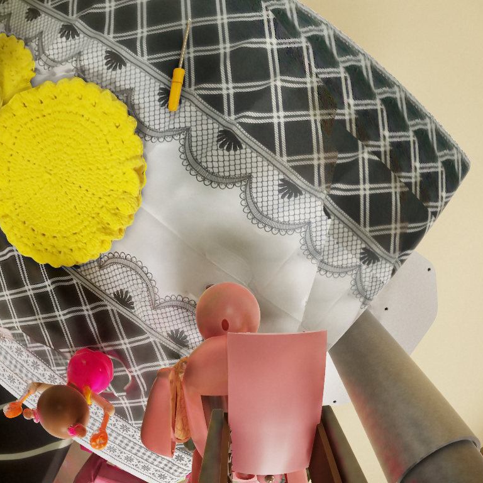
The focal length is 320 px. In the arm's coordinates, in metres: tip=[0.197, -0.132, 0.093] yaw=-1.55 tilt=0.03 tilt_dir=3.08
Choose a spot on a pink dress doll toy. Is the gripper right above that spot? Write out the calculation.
Pink dress doll toy: pixel (75, 400)
Going straight down, the gripper lands at: (262, 365)
Error right in the picture ≈ -0.226 m
Error up in the picture ≈ -0.188 m
Picture right, in the arm's axes = (cos(yaw), sin(yaw)) = (cos(-1.55), sin(-1.55)) = (0.021, -1.000)
Picture up, in the arm's axes = (-sin(yaw), cos(yaw)) = (1.000, 0.021)
Move = error right × picture right + error up × picture up = -0.226 × (0.021, -1.000) + (-0.188) × (1.000, 0.021) = (-0.193, 0.222) m
Goal = tip + move = (0.197, -0.132) + (-0.193, 0.222) = (0.004, 0.090) m
Distance to move = √((-0.193)² + 0.222²) = 0.294 m
Lined up (within 0.02 m)? 0.294 ≥ 0.02, so no
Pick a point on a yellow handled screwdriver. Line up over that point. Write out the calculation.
Yellow handled screwdriver: pixel (175, 85)
Going straight down, the gripper lands at: (262, 365)
Error right in the picture ≈ -0.093 m
Error up in the picture ≈ 0.210 m
Picture right, in the arm's axes = (cos(yaw), sin(yaw)) = (cos(-1.55), sin(-1.55)) = (0.021, -1.000)
Picture up, in the arm's axes = (-sin(yaw), cos(yaw)) = (1.000, 0.021)
Move = error right × picture right + error up × picture up = -0.093 × (0.021, -1.000) + 0.210 × (1.000, 0.021) = (0.208, 0.097) m
Goal = tip + move = (0.197, -0.132) + (0.208, 0.097) = (0.405, -0.035) m
Distance to move = √(0.208² + 0.097²) = 0.230 m
Lined up already (within 0.02 m)? 0.230 ≥ 0.02, so no
